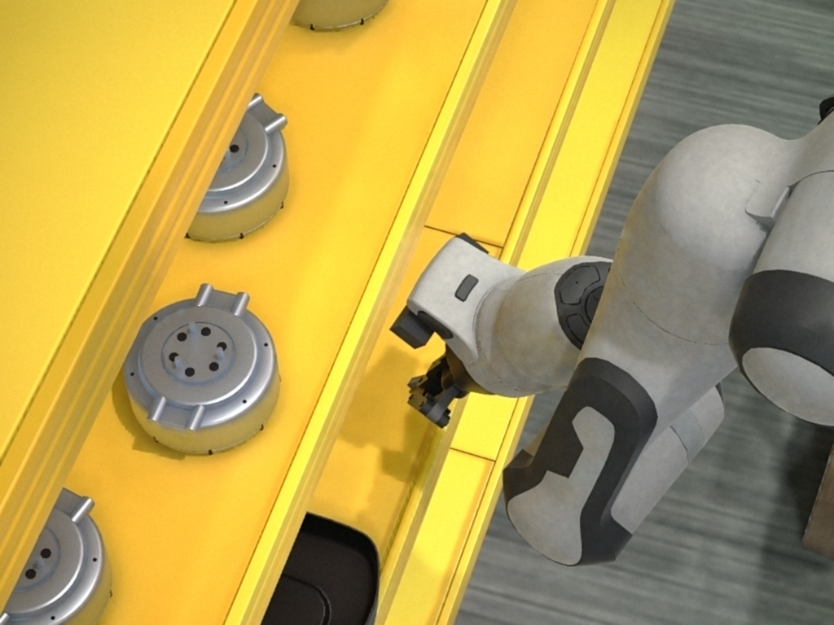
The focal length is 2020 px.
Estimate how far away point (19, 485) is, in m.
0.779
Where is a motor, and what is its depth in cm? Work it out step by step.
Pixel: (219, 364)
Opposite edges: (133, 411), (271, 336)
Size in the image = sqrt((271 - 133)^2 + (411 - 336)^2) = 157 px
Actual size ≈ 9.6 cm
Distance = focal length * actual size / size in the image = 2020 * 9.6 / 157 = 123.5 cm
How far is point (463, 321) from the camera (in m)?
1.483
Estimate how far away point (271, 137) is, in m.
1.338
